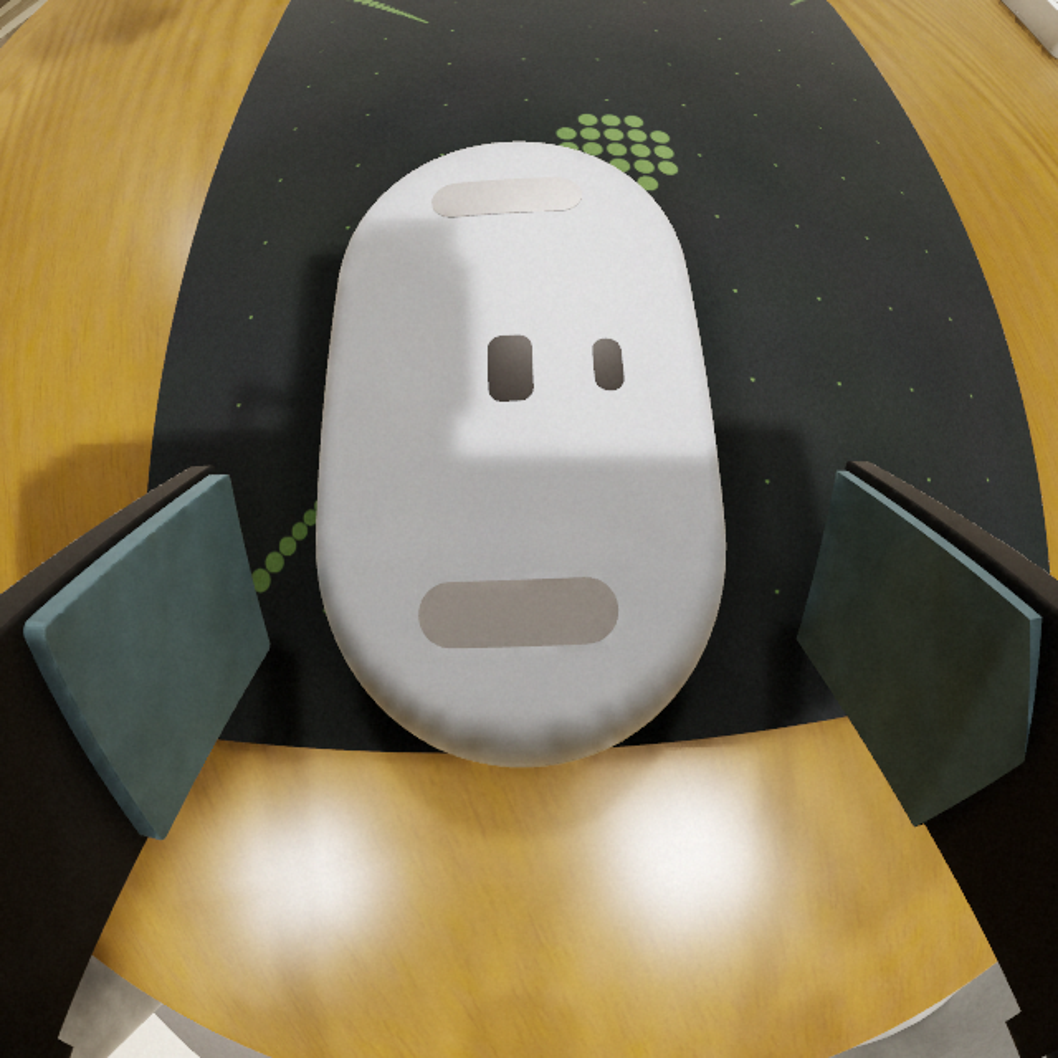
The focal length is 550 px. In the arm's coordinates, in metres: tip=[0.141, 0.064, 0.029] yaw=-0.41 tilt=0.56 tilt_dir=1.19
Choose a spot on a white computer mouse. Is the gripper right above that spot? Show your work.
White computer mouse: at (539, 278)
Going straight down, the gripper lands at: (534, 574)
Offset right in the image ≈ 0.001 m
Offset up in the image ≈ 0.041 m
Image right, in the arm's axes = (cos(yaw), sin(yaw)) = (cos(-0.41), sin(-0.41)) = (0.917, -0.399)
Image up, in the arm's axes = (-sin(yaw), cos(yaw)) = (0.399, 0.917)
Move = offset right · image right + offset up · image up = 0.001 · (0.917, -0.399) + 0.041 · (0.399, 0.917) = (0.017, 0.037) m
Goal = tip + move = (0.141, 0.064) + (0.017, 0.037) = (0.158, 0.101) m
Length of the move = √(0.017² + 0.037²) = 0.041 m
Lined up (within 0.02 m)? 0.041 ≥ 0.02, so no
